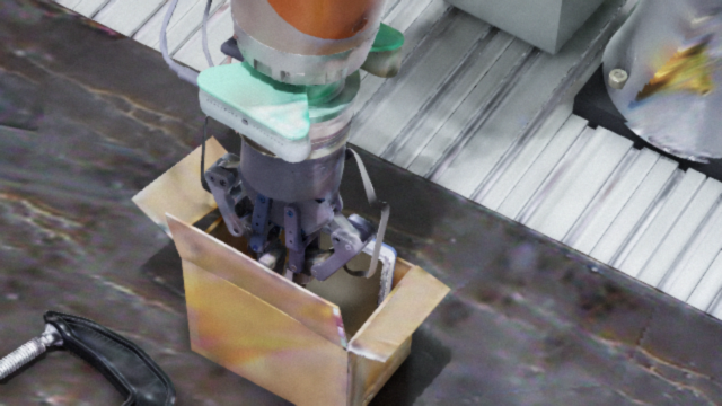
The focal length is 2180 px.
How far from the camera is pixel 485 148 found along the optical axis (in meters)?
1.916

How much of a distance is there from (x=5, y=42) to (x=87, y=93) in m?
0.101

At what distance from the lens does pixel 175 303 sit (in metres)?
1.784

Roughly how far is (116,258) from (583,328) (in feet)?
1.281

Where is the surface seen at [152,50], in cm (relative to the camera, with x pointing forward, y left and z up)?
(197.7, 18.9, 13.9)

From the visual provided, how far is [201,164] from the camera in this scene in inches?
64.42

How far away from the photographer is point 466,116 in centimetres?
194.1

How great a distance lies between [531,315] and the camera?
1789 millimetres

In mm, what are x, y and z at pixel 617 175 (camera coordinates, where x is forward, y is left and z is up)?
(1913, -225, 24)

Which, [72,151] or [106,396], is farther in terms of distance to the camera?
[72,151]

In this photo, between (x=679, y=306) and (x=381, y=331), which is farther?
(x=679, y=306)

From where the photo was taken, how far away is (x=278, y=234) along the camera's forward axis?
1652 mm

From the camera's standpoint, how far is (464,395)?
1.733m

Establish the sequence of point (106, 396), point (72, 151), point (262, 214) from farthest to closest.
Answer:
1. point (72, 151)
2. point (106, 396)
3. point (262, 214)

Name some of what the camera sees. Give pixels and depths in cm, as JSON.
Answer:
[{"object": "open carton", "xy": [221, 311], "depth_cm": 168.6}]

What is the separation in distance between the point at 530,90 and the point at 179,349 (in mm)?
426

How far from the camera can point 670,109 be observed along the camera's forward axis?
6.177 feet

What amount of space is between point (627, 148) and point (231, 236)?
40.0 centimetres
